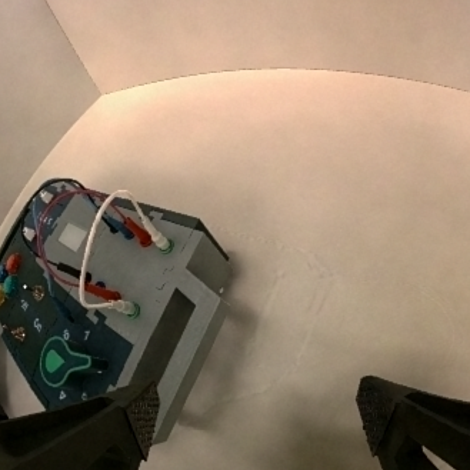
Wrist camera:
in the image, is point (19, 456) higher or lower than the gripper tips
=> Lower.
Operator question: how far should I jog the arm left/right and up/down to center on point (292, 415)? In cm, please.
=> Right 3.1 cm, down 11.0 cm.
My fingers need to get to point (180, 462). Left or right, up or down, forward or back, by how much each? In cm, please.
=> Left 6.8 cm, down 17.2 cm, forward 8.8 cm.
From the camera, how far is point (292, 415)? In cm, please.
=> 18.5 cm.
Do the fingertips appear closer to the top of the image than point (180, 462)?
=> Yes.
